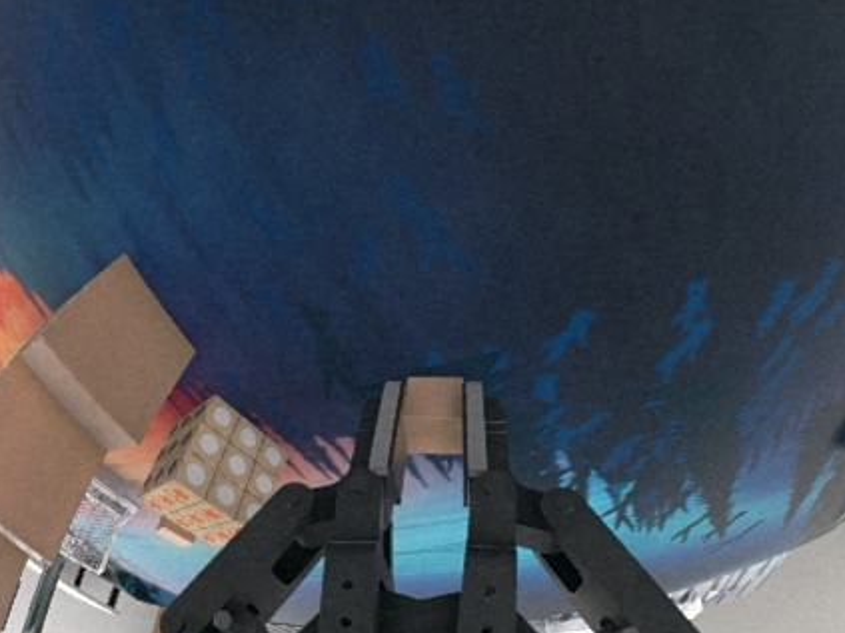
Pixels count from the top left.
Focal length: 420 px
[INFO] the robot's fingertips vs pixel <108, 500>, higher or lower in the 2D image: higher
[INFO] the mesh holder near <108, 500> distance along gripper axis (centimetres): 1.9
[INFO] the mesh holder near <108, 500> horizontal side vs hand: left
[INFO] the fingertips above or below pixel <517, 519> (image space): above
